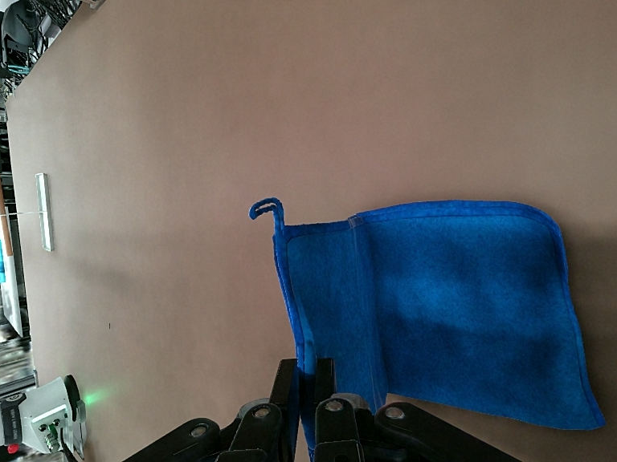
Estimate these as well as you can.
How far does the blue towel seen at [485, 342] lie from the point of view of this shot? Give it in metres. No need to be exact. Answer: The blue towel seen at [485, 342] sits about 0.23 m away.
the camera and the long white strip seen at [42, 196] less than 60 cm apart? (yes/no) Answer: No.
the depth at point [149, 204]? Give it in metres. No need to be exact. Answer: Looks like 0.60 m.
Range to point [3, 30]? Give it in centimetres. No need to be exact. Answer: Looks like 108 cm.
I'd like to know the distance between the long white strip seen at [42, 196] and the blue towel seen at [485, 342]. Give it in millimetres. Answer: Around 1326 mm, point to point.
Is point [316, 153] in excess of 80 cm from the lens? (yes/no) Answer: No.
